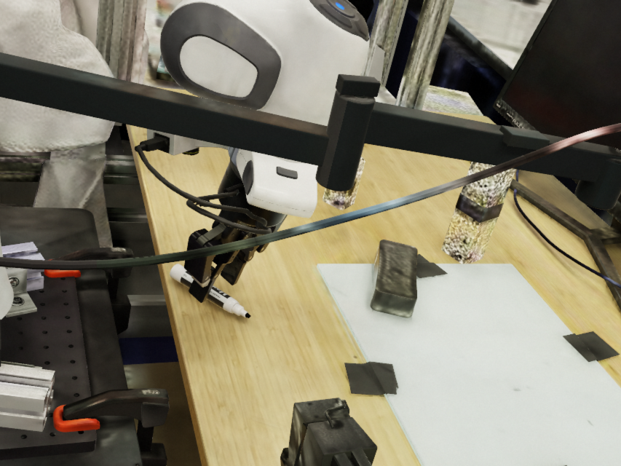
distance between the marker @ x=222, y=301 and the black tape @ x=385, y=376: 8 inches.
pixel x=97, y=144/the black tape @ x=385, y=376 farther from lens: Pixel x=97, y=144.
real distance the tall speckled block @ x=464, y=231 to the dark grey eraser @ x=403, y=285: 7 inches.
